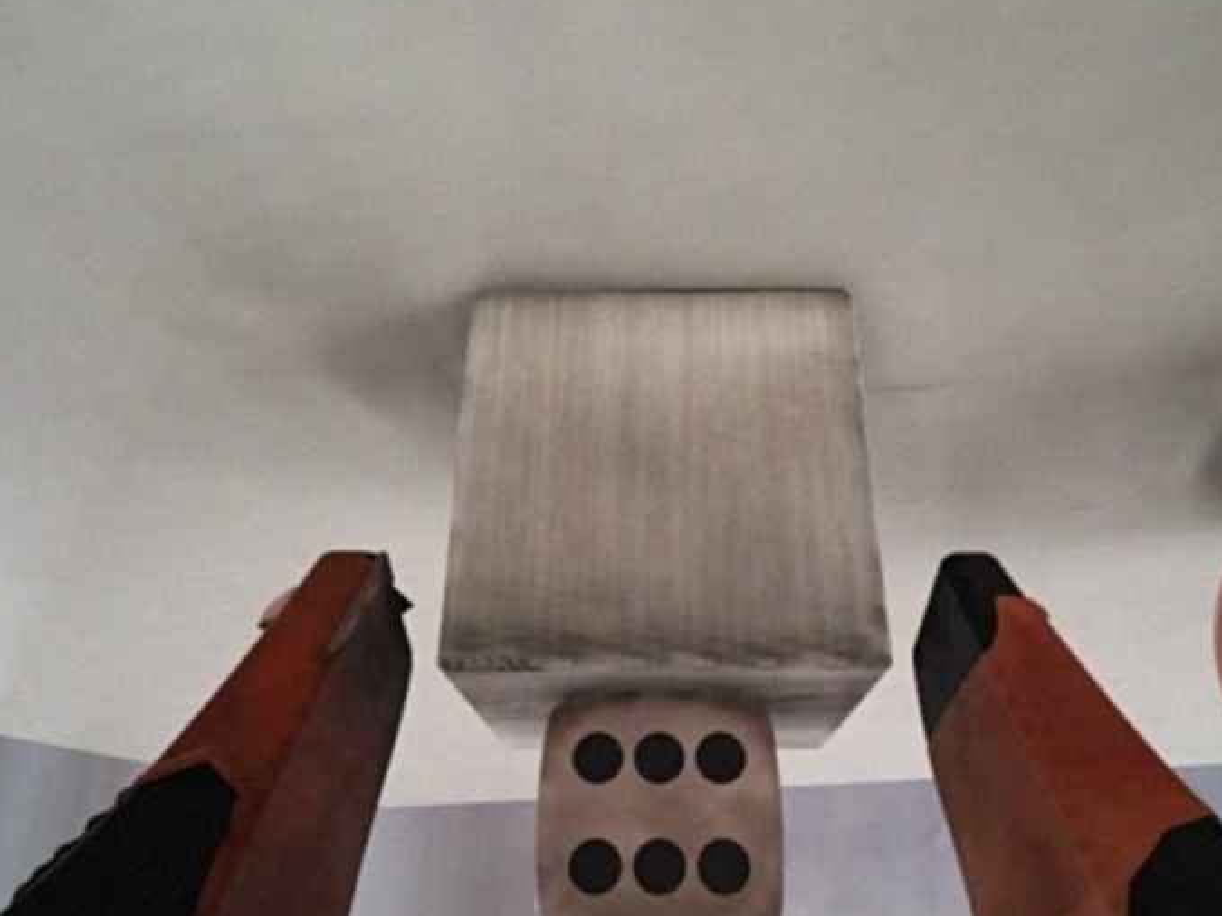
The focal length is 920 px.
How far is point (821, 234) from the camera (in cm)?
10.8
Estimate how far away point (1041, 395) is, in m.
0.141
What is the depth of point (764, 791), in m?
0.098
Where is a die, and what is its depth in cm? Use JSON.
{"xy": [663, 786], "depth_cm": 9.8}
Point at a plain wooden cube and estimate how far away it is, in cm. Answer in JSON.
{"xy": [587, 480], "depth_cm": 10.5}
